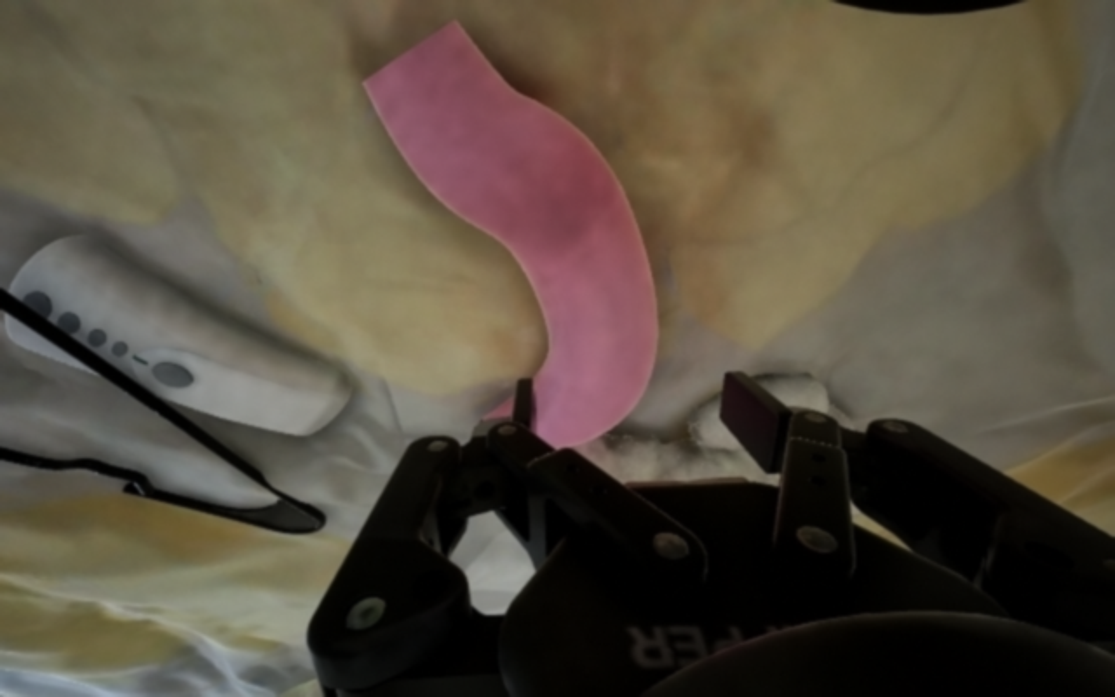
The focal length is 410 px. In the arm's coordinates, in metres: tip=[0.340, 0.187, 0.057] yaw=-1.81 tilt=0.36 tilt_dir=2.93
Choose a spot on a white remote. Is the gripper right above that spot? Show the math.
White remote: pixel (173, 335)
Going straight down, the gripper lands at: (618, 361)
Error right in the image ≈ -0.199 m
Error up in the image ≈ 0.010 m
Image right, in the arm's axes = (cos(yaw), sin(yaw)) = (cos(-1.81), sin(-1.81)) = (-0.237, -0.972)
Image up, in the arm's axes = (-sin(yaw), cos(yaw)) = (0.972, -0.237)
Move = error right × image right + error up × image up = -0.199 × (-0.237, -0.972) + 0.010 × (0.972, -0.237) = (0.057, 0.191) m
Goal = tip + move = (0.340, 0.187) + (0.057, 0.191) = (0.397, 0.378) m
Length of the move = √(0.057² + 0.191²) = 0.199 m
Lined up (within 0.02 m)? 0.199 ≥ 0.02, so no
